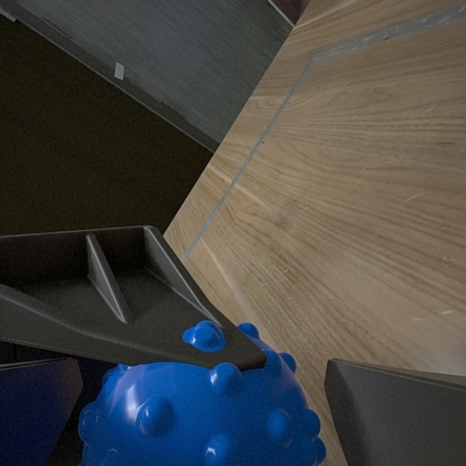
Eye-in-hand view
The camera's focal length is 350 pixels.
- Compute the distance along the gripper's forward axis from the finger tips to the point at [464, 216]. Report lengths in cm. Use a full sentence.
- The approach-axis offset between the TCP and the point at [464, 216] is 13.1 cm.
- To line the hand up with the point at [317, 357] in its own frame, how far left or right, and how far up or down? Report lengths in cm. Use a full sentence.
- The in-plane displacement from the gripper axis to the point at [317, 357] amounts to 7.4 cm right and 12.1 cm down.
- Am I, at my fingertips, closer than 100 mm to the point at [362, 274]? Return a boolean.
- False
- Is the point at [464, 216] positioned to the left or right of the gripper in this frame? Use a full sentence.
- For alignment with the point at [464, 216], the direction of travel is right.
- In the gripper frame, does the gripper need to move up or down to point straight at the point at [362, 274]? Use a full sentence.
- In the gripper's frame, the vertical direction toward the point at [362, 274] is down.
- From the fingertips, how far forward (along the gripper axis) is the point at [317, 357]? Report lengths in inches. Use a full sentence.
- Moving straight along its axis, the tool tip reaches the level of the point at [317, 357] after 4.9 in.
